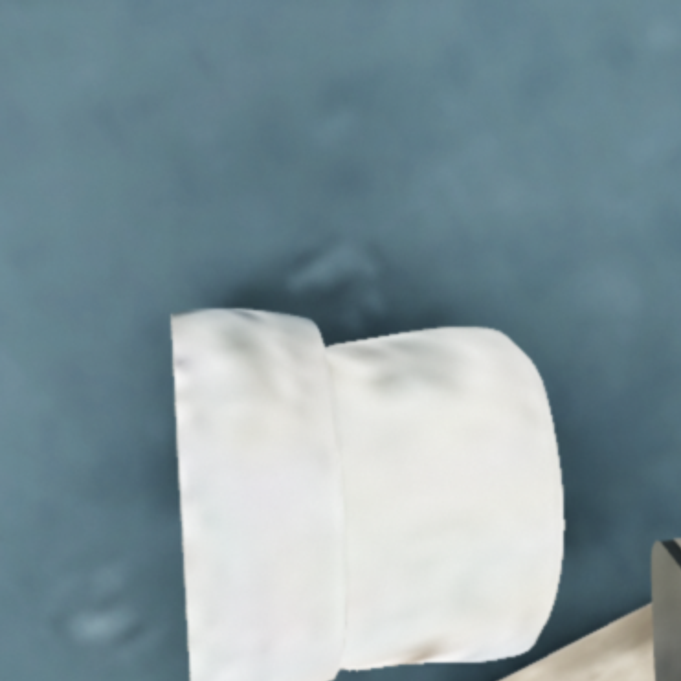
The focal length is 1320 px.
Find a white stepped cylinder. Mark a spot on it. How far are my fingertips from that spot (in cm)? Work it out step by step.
Where the fingertips would meet: at (317, 638), depth ≈ 15.6 cm
White stepped cylinder: at (467, 557), depth ≈ 16.7 cm
Forward = object depth − fingertip depth = 16.7 − 15.6 = 1.1 cm
Right of the fingertips ≈ 1.9 cm
Down from the fingertips ≈ -0.8 cm
Distance = √(forward² + right² + down²) = √(1.1² + 1.9² + (-0.8)²) = 2.3 cm
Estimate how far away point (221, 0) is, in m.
0.199
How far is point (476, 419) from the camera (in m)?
0.169
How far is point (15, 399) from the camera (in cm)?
21.4
